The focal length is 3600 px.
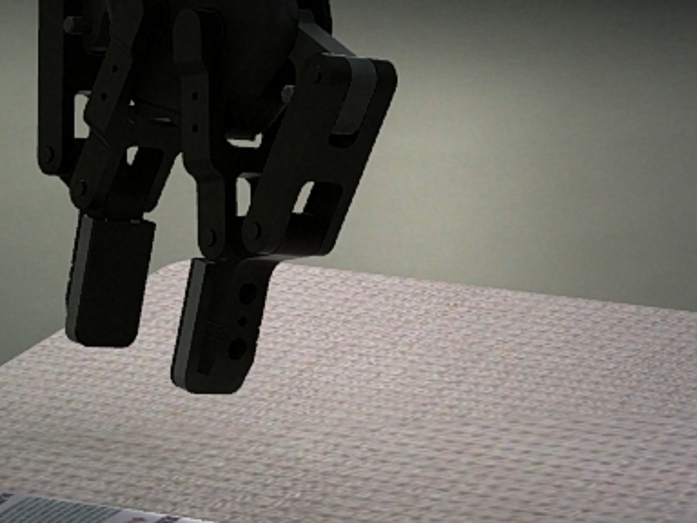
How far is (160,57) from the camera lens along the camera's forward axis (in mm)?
1014

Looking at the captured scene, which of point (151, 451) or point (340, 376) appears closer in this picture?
point (151, 451)

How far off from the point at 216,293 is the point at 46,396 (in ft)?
1.520

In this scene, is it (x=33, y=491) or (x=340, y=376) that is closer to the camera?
(x=33, y=491)

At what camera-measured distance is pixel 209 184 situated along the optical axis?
3.262 ft

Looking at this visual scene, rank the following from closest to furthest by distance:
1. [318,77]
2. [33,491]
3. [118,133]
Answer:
1. [318,77]
2. [118,133]
3. [33,491]

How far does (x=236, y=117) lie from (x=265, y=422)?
1.454ft

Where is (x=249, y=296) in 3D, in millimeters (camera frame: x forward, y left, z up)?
(1003, 28, -10)

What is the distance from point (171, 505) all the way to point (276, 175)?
0.370 meters

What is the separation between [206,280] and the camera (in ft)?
3.272

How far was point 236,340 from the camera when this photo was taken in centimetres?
100.4

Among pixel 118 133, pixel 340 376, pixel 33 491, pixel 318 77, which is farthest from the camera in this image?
pixel 340 376

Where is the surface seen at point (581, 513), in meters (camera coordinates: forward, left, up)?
(1.328, -0.086, -0.093)

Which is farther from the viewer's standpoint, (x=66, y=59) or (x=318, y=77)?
(x=66, y=59)

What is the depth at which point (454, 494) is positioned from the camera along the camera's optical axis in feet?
4.412

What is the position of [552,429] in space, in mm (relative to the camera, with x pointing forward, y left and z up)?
(1428, -81, -66)

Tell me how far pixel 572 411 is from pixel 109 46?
0.474 meters

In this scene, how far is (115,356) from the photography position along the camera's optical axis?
1.510m

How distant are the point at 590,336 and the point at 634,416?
0.117m

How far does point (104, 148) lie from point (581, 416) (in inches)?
17.95

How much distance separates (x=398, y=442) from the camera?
1.406 metres

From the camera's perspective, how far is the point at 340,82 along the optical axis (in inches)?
37.83

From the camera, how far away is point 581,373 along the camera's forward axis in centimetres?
150.6
